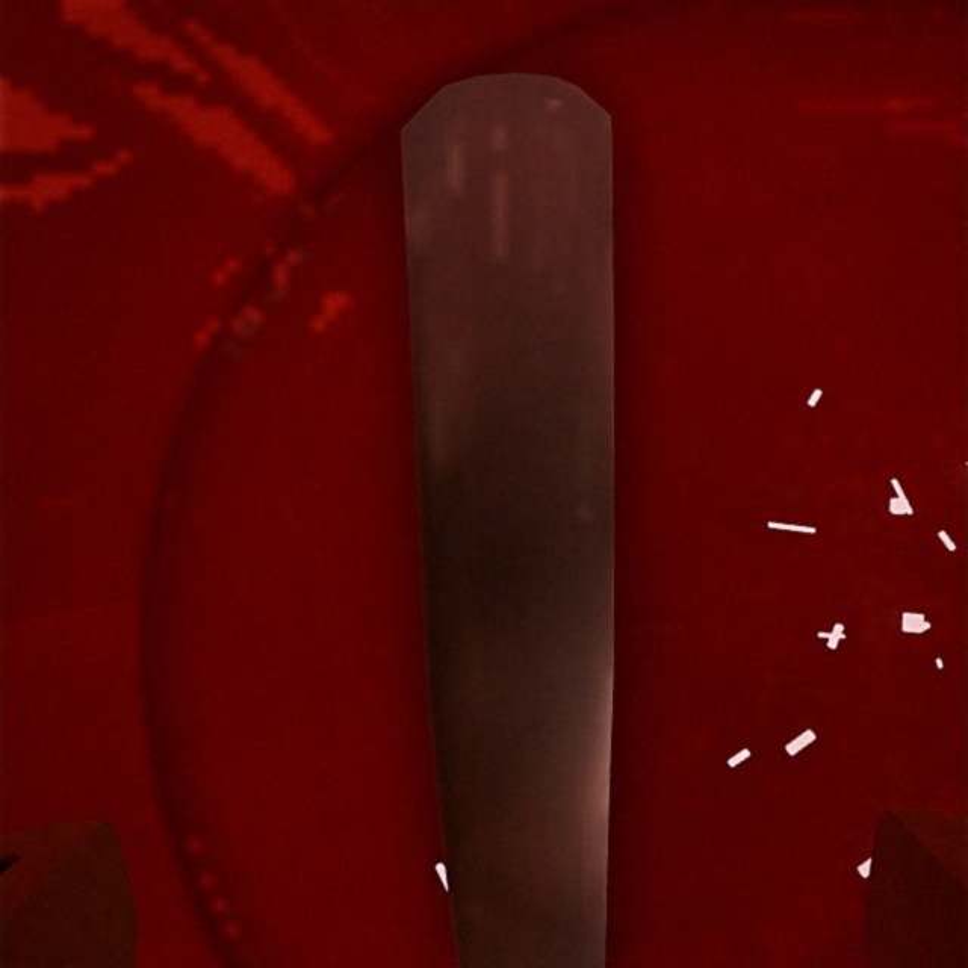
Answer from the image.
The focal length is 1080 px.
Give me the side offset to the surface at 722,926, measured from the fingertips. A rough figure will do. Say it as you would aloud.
Four centimetres to the right

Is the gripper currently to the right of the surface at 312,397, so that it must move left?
Yes

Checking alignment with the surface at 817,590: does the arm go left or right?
Right

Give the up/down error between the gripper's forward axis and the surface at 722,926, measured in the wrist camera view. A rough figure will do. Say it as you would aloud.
Seven centimetres down

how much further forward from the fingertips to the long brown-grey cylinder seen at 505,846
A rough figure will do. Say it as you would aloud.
Four centimetres

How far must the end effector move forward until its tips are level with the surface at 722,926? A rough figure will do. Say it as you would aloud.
Six centimetres

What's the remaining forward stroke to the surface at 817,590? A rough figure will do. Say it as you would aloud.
Eight centimetres

